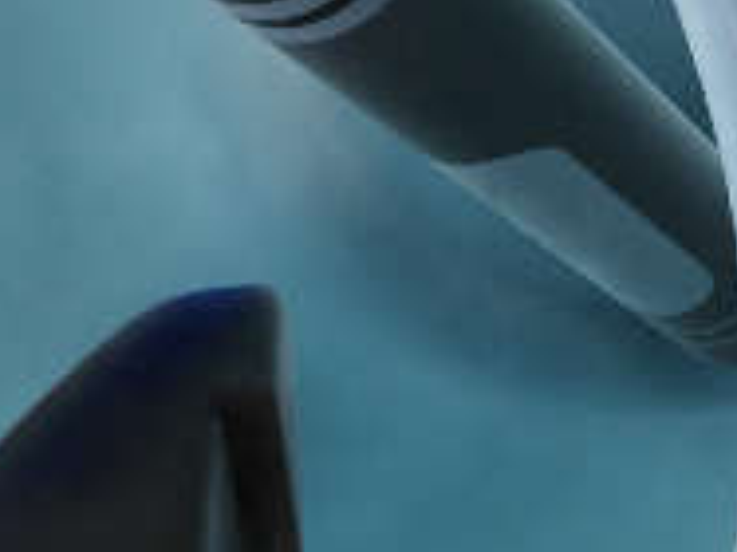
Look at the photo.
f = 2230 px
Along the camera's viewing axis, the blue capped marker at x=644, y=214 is 16.3cm out.
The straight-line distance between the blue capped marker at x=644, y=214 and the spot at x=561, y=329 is 5.2cm.
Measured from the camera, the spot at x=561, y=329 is 21.3cm away.
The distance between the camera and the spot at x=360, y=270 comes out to 21.7cm.
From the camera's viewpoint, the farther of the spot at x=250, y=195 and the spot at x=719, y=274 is the spot at x=250, y=195.
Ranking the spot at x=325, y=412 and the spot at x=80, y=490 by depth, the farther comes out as the spot at x=325, y=412.
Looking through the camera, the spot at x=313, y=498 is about 18.5cm away.
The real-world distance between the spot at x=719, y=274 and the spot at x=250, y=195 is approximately 5.4cm.
